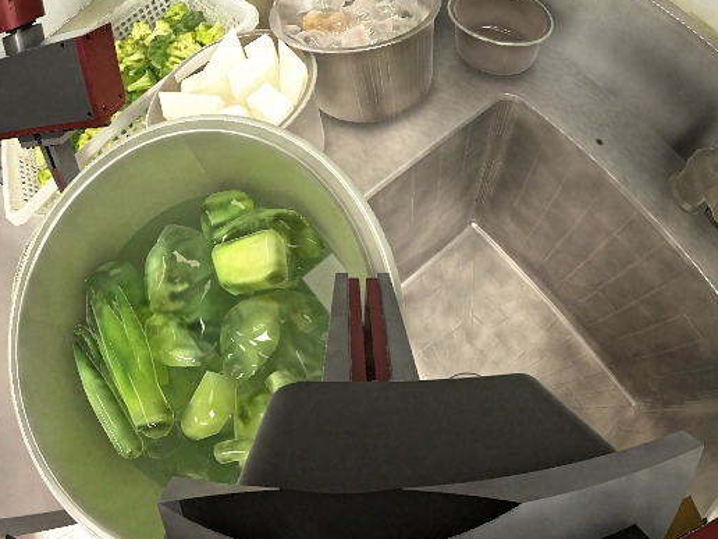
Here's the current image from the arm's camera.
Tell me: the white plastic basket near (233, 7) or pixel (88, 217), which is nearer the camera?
Pixel (88, 217).
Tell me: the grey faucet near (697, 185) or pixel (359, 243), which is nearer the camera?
Pixel (359, 243).
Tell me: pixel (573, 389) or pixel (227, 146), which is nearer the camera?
Pixel (227, 146).
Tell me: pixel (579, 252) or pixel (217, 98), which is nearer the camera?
Pixel (217, 98).
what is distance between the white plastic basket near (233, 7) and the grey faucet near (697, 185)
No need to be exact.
57 centimetres.
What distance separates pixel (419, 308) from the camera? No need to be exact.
70 centimetres.
